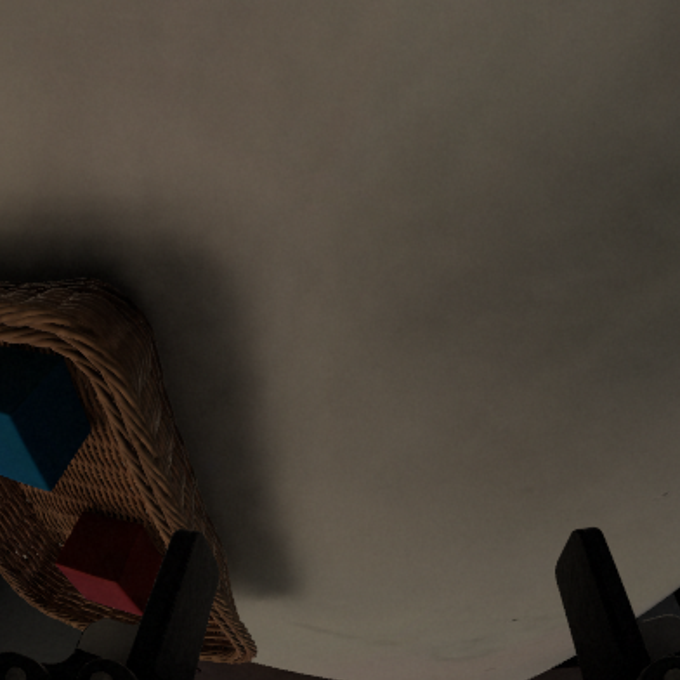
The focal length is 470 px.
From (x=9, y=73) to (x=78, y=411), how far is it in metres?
0.168

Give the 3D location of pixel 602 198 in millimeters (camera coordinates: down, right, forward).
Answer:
(-51, 103, 157)

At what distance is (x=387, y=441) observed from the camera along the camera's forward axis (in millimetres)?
230

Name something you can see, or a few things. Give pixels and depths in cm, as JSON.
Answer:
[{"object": "red cube", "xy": [98, 569], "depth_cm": 24.9}]

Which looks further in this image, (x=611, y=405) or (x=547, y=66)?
(x=611, y=405)

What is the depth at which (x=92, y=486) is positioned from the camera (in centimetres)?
27.4

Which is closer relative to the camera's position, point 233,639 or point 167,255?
point 167,255

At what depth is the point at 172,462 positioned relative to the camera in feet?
0.715

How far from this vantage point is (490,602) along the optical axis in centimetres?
33.2

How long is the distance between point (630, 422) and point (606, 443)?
1.8 cm

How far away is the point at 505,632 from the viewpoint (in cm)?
37.2

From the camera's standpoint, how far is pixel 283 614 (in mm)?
358

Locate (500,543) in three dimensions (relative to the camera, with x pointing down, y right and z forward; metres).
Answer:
(0.140, 0.100, 0.281)

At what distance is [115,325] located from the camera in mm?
171

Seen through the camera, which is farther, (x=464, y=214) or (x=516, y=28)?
(x=464, y=214)

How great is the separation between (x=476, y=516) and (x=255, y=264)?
194 mm

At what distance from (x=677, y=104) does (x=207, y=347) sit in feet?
0.743

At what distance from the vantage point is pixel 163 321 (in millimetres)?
203
